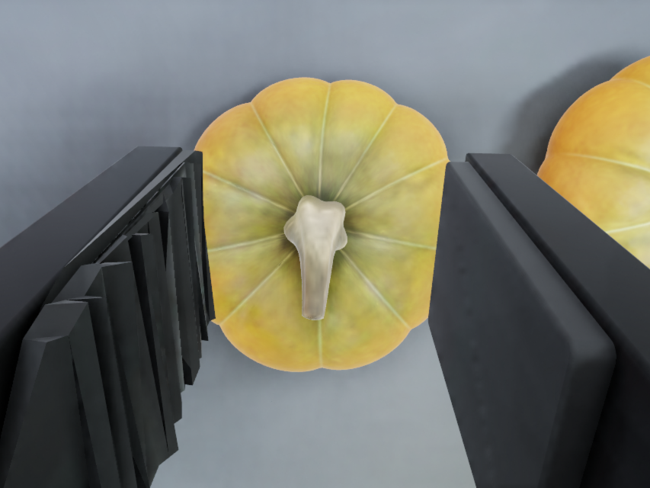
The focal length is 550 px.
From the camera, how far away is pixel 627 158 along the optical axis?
13.8 cm

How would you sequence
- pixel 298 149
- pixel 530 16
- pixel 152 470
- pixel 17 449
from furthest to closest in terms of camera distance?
pixel 530 16
pixel 298 149
pixel 152 470
pixel 17 449

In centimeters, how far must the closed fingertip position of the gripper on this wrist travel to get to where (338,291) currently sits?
5.2

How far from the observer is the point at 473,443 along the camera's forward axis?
0.061 meters

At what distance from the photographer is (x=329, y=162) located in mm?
134

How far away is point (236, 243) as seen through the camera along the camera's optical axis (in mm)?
136

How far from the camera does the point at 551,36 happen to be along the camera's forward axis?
7.22 inches

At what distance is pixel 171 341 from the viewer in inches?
2.55

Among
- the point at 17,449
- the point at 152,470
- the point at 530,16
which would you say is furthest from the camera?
the point at 530,16

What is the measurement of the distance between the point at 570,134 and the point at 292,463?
137 millimetres

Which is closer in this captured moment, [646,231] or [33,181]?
[646,231]

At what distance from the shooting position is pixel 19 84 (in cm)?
18.4

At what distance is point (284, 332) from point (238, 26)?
107 millimetres

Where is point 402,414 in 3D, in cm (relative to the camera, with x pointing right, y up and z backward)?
(2.7, -5.8, -19.0)

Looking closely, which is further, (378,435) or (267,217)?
(378,435)

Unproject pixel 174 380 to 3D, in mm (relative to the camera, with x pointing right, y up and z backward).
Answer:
(-18, -16, -66)

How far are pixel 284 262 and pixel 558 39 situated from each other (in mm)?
122

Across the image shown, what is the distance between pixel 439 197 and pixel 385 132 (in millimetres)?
21

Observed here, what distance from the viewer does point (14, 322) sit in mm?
37

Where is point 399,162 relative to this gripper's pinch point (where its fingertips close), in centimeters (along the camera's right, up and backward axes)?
(1.8, 1.9, -4.9)

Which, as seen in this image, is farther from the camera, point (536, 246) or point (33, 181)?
point (33, 181)

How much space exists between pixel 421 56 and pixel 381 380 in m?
0.109

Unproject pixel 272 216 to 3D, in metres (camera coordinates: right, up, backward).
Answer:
(-0.013, 0.007, -0.137)

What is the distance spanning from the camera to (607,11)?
0.183m

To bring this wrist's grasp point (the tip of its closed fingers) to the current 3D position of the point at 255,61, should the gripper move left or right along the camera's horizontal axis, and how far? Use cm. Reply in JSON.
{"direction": "left", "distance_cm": 2.3}

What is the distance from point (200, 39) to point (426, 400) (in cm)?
14.3

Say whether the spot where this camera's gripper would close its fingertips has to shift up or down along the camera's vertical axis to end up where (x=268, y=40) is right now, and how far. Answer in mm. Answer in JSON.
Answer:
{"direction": "up", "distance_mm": 67}
